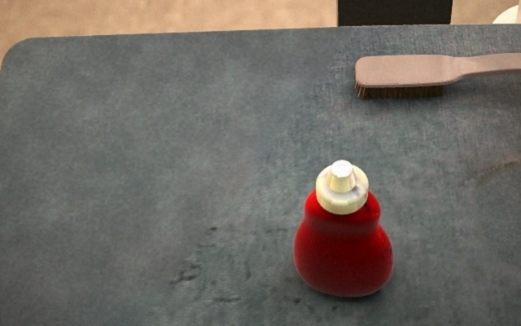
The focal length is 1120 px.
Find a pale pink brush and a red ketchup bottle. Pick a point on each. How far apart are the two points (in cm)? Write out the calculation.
Pale pink brush: pixel (377, 72), depth ~ 115.3 cm
Red ketchup bottle: pixel (333, 242), depth ~ 96.5 cm
Gap across the image ~ 17.1 cm
Depth gap = 115.3 - 96.5 = 18.8 cm
Total distance = sqrt(gap across the image**2 + depth gap**2) = sqrt(17.1**2 + 18.8**2) = 25.4 cm
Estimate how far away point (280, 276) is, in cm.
105.9
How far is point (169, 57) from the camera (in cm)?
122.6
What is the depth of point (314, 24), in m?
2.20
